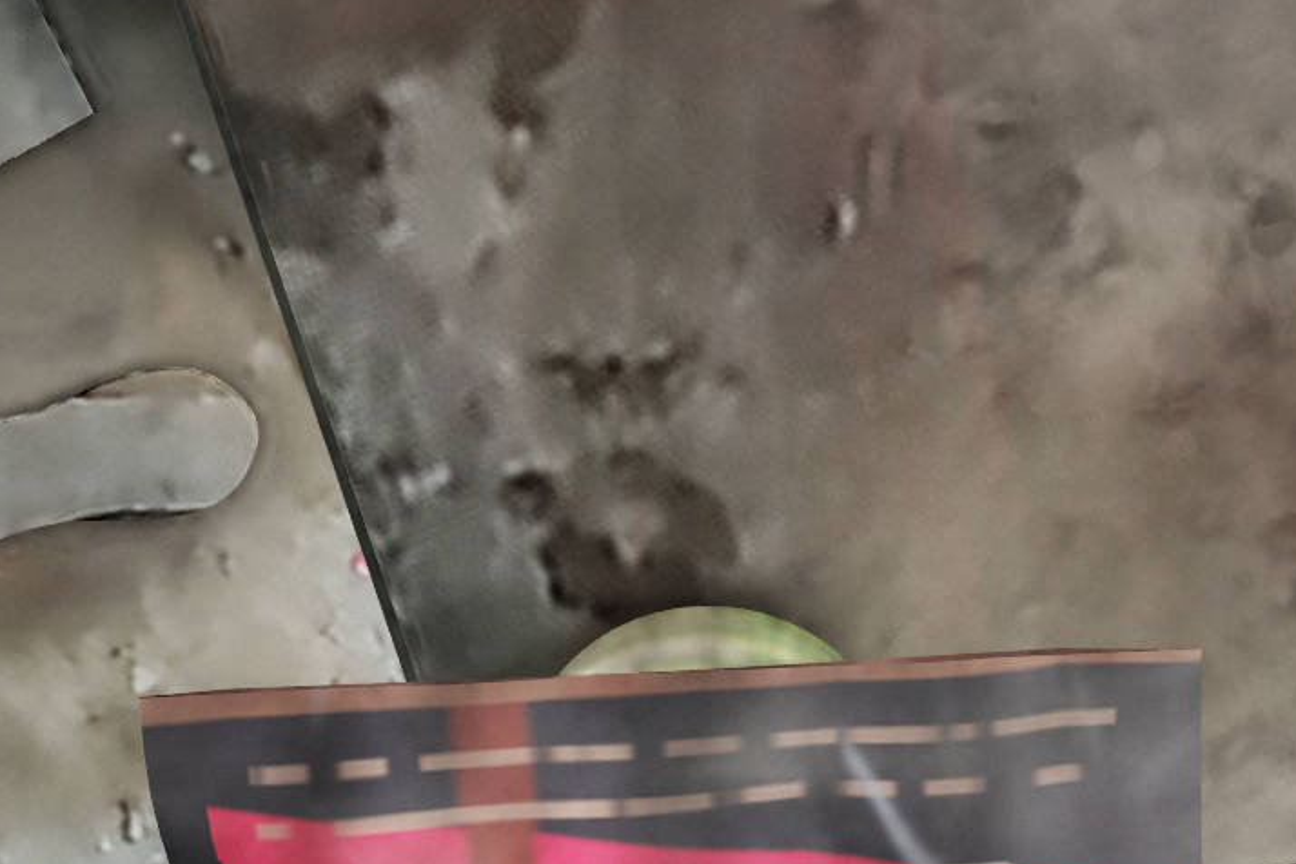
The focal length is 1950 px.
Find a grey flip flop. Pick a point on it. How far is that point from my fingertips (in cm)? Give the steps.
Where the fingertips would meet: at (683, 859), depth ≈ 10.7 cm
Grey flip flop: at (147, 431), depth ≈ 135.9 cm
Forward = object depth - fingertip depth = 135.9 - 10.7 = 125.2 cm
Right of the fingertips ≈ -33.4 cm
Down from the fingertips ≈ -14.7 cm
Total distance = √(forward² + right² + down²) = √(125.2² + (-33.4)² + (-14.7)²) = 130.4 cm
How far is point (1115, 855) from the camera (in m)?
0.159
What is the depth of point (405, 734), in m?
0.159
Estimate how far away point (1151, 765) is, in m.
0.156
